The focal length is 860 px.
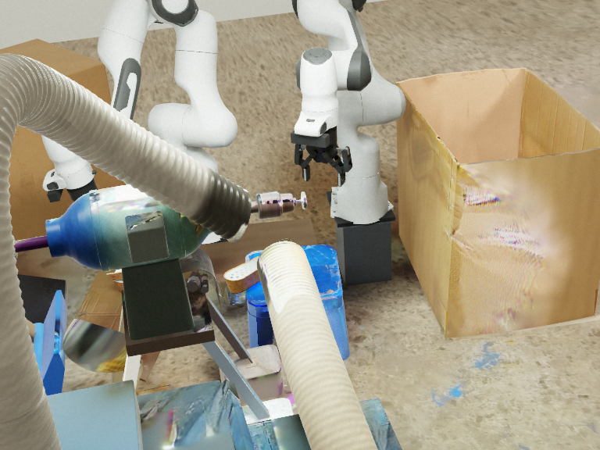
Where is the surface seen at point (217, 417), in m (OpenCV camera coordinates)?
(-0.149, 0.348, 1.553)

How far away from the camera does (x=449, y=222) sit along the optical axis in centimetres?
217.0

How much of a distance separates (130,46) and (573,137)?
3.978 ft

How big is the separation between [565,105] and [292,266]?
1.083 metres

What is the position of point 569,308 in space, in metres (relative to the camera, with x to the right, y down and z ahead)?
(0.731, 0.225, 2.323)

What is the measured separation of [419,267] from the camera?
252.3 cm

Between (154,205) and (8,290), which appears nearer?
(8,290)

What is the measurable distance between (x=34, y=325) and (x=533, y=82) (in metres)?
1.580

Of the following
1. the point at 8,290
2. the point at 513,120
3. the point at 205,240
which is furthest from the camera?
the point at 513,120

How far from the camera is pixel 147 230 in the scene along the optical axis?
1648 mm

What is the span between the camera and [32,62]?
133.0cm

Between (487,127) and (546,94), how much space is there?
0.879ft

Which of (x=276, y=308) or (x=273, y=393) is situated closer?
(x=276, y=308)

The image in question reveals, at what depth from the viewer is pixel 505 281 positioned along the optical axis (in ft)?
7.333

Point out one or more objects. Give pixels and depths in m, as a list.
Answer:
- grinding machine (108, 220): 1.694 m
- tan hose (316, 349): 1.546 m
- open brown box (502, 191): 2.108 m
- ribbed hose (162, 166): 1.574 m

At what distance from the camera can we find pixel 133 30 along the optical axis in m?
2.172

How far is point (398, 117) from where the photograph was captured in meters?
2.344

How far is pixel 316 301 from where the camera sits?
1656 mm
